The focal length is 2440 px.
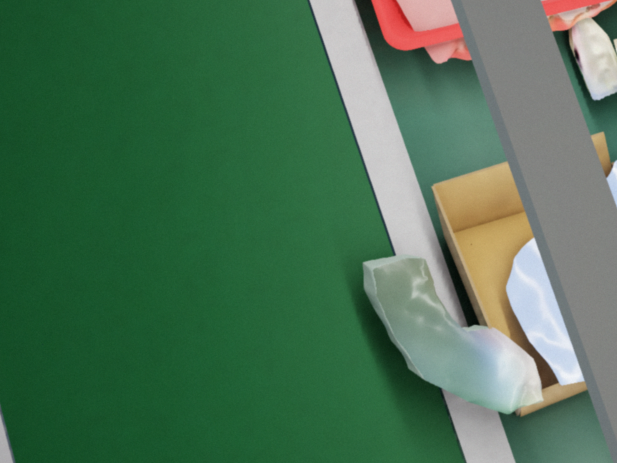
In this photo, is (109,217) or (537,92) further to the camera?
(109,217)

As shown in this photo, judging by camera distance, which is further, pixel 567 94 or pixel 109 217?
pixel 109 217

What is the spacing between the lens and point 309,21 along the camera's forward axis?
2.452m

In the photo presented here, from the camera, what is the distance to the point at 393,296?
2277 mm

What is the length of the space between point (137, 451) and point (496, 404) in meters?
0.348

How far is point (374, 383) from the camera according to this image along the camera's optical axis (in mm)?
2308

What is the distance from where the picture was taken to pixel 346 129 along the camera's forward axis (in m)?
2.406

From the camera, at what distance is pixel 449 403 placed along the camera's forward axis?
2292 millimetres

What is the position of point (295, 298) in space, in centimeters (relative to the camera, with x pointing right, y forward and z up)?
(-1.3, 234.6, -6.4)

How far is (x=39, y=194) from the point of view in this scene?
2406 mm

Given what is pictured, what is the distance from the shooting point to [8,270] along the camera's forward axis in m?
2.379

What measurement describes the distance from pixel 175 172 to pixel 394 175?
0.216 meters

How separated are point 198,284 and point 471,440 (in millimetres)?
306

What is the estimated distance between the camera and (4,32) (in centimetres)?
247.4

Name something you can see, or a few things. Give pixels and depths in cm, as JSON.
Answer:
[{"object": "translucent pale green wrap", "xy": [499, 371], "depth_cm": 221.6}]

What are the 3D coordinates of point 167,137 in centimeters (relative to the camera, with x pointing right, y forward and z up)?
(-14.0, 241.8, 9.3)

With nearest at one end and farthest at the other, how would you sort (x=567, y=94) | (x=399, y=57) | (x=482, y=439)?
(x=567, y=94) < (x=482, y=439) < (x=399, y=57)

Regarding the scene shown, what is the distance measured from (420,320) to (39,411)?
1.230ft
